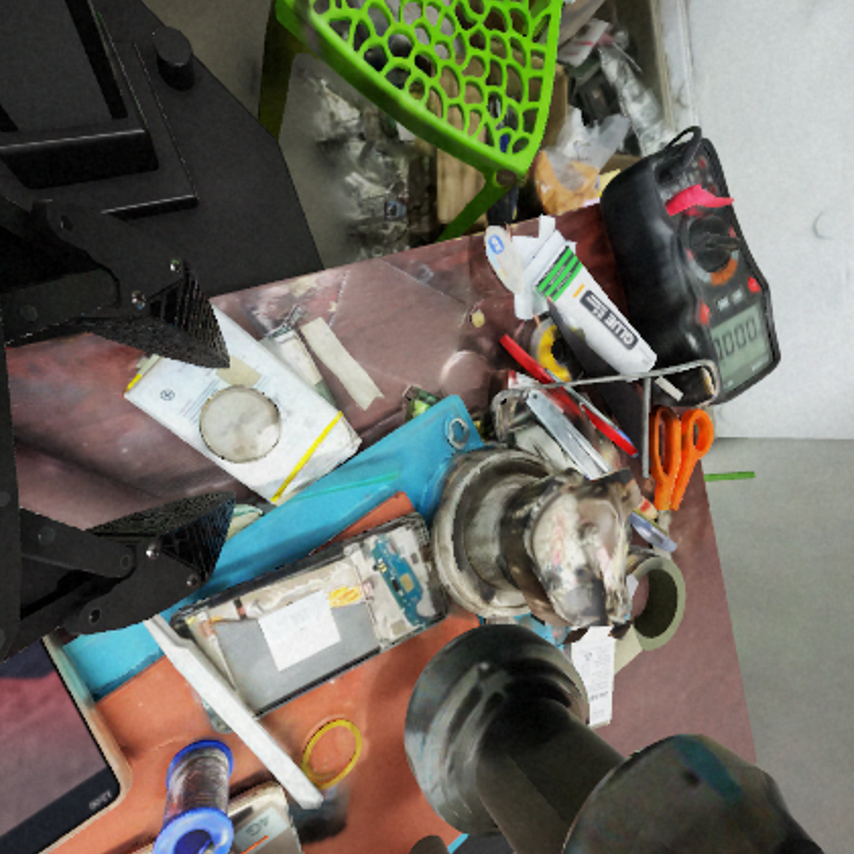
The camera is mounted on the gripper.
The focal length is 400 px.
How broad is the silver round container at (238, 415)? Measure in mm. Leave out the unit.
40
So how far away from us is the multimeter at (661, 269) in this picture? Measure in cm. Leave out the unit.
29.2
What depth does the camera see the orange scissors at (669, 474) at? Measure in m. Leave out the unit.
0.351
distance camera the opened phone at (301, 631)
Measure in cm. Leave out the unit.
21.7
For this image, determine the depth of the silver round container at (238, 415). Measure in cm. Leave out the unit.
20.4
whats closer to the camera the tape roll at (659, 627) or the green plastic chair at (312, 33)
tape roll
